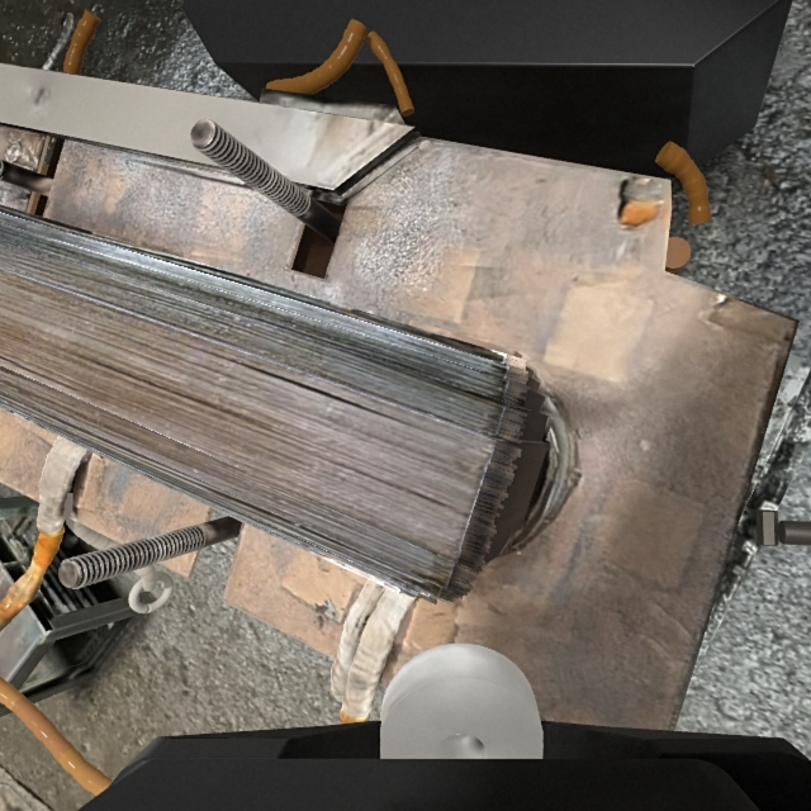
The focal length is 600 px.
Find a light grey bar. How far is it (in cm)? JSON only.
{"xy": [273, 131], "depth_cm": 29.1}
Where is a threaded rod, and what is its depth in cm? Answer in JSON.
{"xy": [241, 161], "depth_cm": 22.3}
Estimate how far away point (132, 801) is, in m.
0.06
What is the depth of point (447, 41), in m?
0.55
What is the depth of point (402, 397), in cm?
19.0
